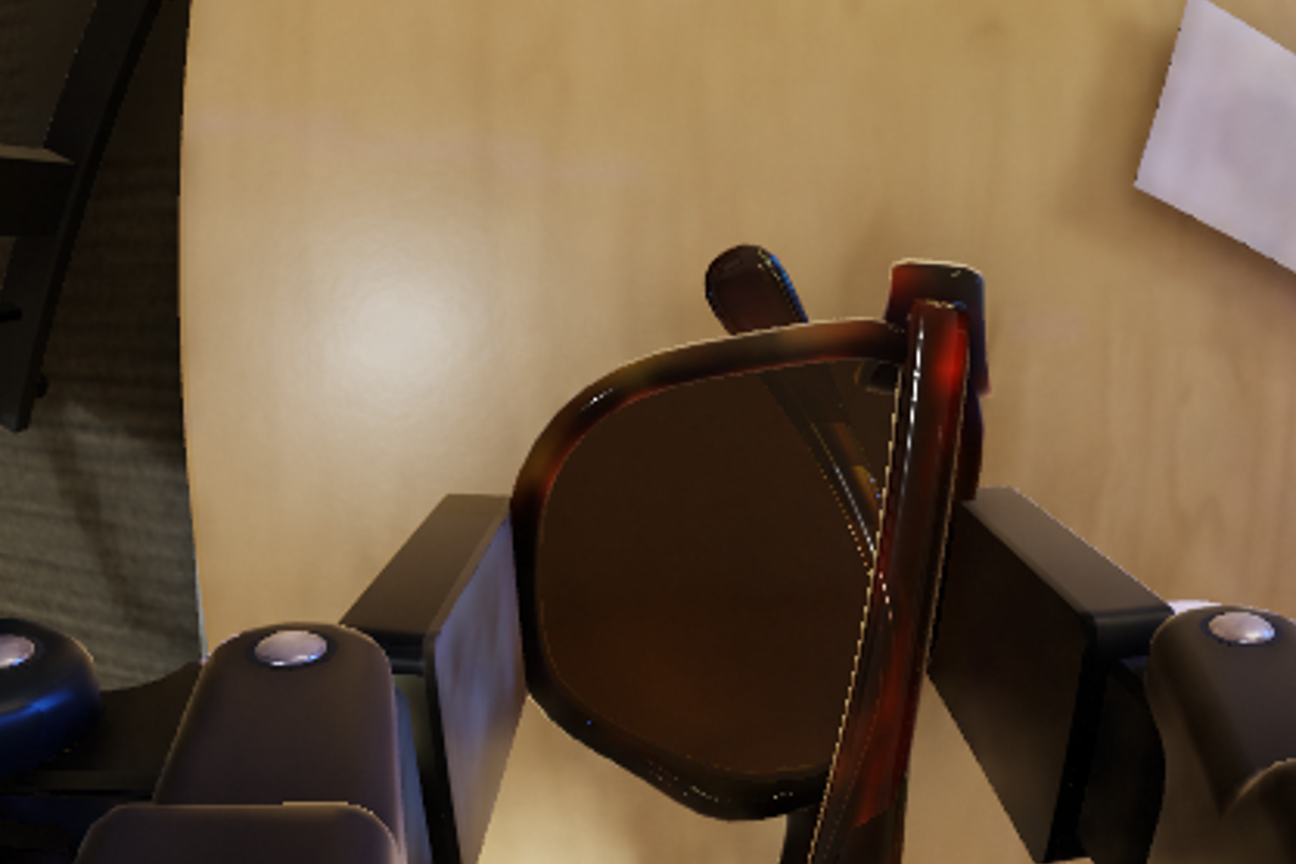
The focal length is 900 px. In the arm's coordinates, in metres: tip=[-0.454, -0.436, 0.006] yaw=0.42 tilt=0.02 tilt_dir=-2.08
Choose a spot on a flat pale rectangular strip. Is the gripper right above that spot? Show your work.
Flat pale rectangular strip: at (1294, 206)
Going straight down, the gripper lands at: (719, 493)
Offset right in the picture ≈ 0.097 m
Offset up in the picture ≈ 0.045 m
Picture right, in the arm's axes = (cos(yaw), sin(yaw)) = (cos(0.42), sin(0.42)) = (0.913, 0.408)
Picture up, in the arm's axes = (-sin(yaw), cos(yaw)) = (-0.408, 0.913)
Move = offset right × picture right + offset up × picture up = 0.097 × (0.913, 0.408) + 0.045 × (-0.408, 0.913) = (0.070, 0.081) m
Goal = tip + move = (-0.454, -0.436) + (0.070, 0.081) = (-0.384, -0.355) m
Distance to move = √(0.070² + 0.081²) = 0.107 m
Lined up (within 0.02 m)? 0.107 ≥ 0.02, so no
